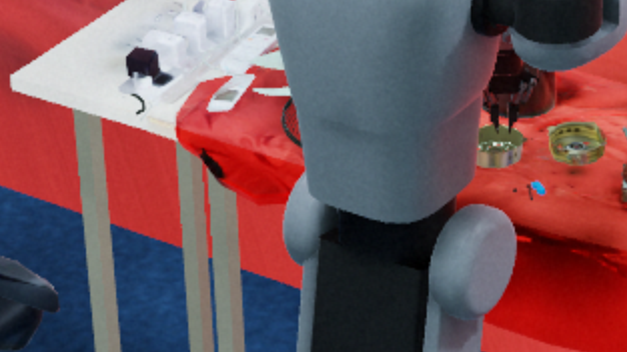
Input: Tell me the distance between the camera and the gold motor housing located at [595, 149]. (Unit: feet)
Output: 11.5
Input: From where this photo was taken, how far away is the spot at [535, 89] (feet)?
Output: 11.8
Input: How far back from the lens is the spot at [547, 107] (feet)?
Output: 11.9
Input: what depth is the spot at [557, 27] at
(Unit: feet)
Output: 9.1
